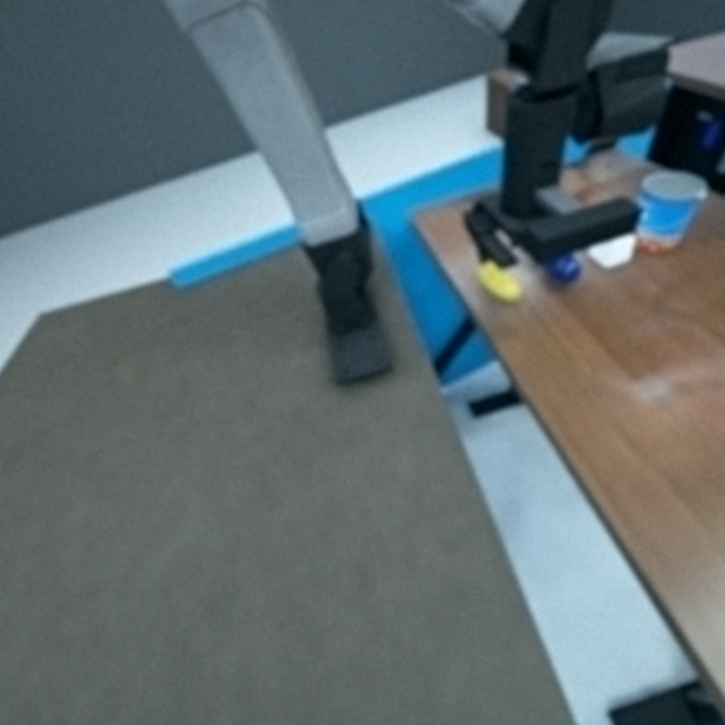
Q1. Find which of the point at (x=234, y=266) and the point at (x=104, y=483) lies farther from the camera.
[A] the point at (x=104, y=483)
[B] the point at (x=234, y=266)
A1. B

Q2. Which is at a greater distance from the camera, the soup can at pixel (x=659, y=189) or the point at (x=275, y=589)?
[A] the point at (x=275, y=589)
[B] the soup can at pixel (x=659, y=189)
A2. B

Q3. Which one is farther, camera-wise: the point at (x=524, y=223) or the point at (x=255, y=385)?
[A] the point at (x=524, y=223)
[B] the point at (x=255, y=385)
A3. B

